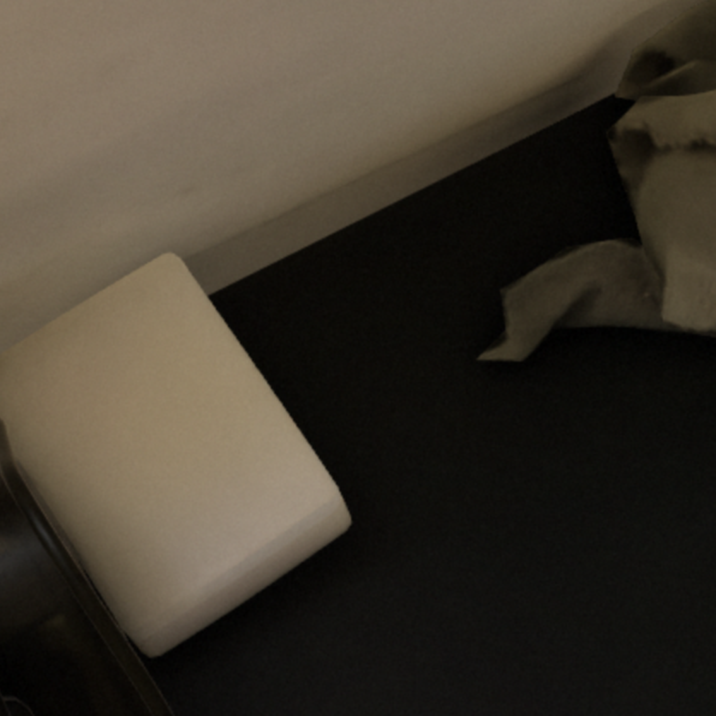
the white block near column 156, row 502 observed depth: 80.6 centimeters.
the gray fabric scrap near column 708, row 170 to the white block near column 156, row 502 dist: 27.0 centimeters.
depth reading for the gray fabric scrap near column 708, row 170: 89.0 centimeters.
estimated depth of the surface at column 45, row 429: 81.9 centimeters.
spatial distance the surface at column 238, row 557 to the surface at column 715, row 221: 24.6 centimeters.
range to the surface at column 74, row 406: 82.1 centimeters.
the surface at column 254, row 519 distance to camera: 80.1 centimeters.
